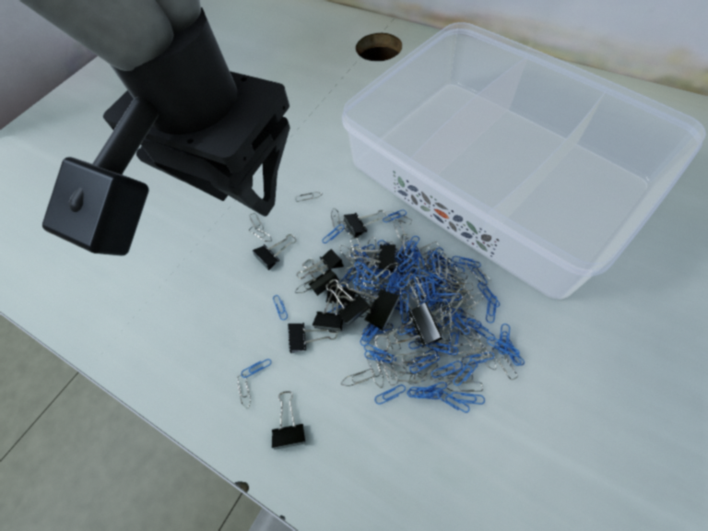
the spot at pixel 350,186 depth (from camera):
44.8 centimetres
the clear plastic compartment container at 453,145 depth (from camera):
43.0 centimetres
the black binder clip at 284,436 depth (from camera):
32.0 centimetres
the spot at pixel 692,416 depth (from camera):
31.2 centimetres
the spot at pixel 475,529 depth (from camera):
28.7 centimetres
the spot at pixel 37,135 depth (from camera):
52.8 centimetres
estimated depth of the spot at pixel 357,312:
34.8 centimetres
